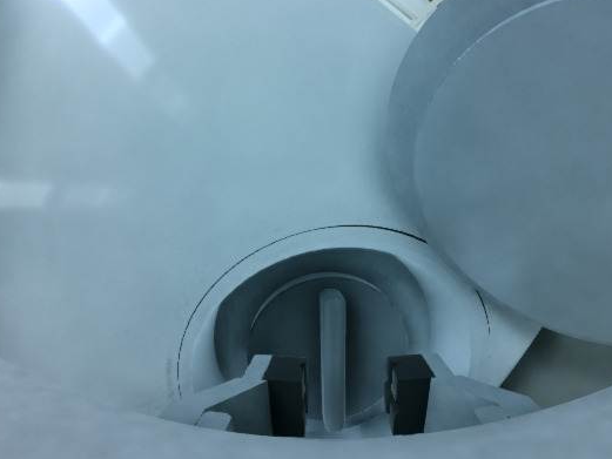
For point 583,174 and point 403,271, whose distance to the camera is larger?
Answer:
point 403,271
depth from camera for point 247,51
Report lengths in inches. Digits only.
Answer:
3.3
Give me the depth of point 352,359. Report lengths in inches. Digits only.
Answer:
4.8
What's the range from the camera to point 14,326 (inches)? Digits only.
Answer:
3.3
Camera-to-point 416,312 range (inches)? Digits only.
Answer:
5.2
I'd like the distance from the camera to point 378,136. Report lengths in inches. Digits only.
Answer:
3.5
